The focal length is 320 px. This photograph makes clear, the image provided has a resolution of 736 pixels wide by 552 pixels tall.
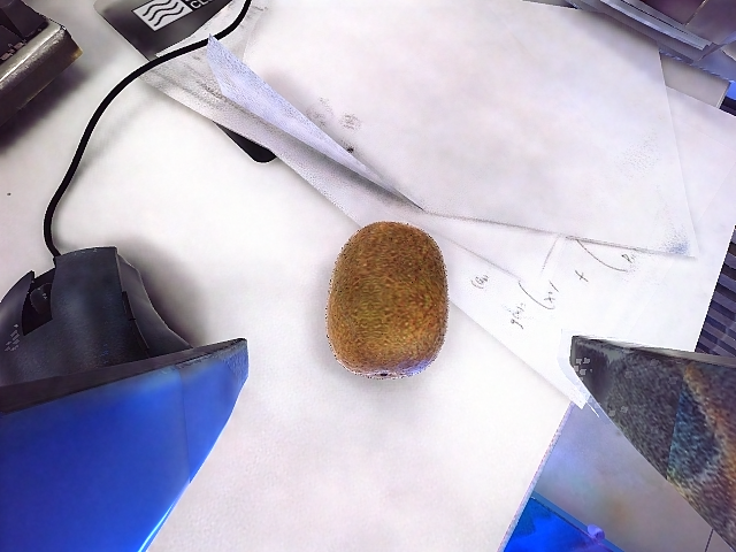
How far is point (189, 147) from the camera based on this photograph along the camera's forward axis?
0.21 meters

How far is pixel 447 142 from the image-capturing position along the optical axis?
0.676 feet

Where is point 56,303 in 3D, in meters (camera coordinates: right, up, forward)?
(-0.131, -0.011, 0.134)

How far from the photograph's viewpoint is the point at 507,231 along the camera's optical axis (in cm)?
18.6

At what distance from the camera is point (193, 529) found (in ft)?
0.45

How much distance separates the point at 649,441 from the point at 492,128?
0.20m

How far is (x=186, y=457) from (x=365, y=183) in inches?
6.55

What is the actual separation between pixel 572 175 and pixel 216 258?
8.70 inches

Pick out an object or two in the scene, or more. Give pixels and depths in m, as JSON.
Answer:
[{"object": "white paper", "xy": [500, 145], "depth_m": 0.206}, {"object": "brown kiwi", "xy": [388, 281], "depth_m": 0.119}]

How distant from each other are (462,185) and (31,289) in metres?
0.23

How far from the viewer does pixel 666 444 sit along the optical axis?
0.205 ft

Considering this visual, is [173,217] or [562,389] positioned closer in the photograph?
[562,389]

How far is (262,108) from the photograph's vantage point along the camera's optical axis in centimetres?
18.6

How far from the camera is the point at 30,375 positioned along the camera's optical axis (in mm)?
121

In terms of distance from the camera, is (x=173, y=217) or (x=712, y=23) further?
(x=712, y=23)

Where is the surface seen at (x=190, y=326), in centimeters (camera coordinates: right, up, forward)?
(-9.3, -2.6, 16.7)

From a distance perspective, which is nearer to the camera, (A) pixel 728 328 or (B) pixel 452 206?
(B) pixel 452 206

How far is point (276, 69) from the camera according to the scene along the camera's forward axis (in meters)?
0.22
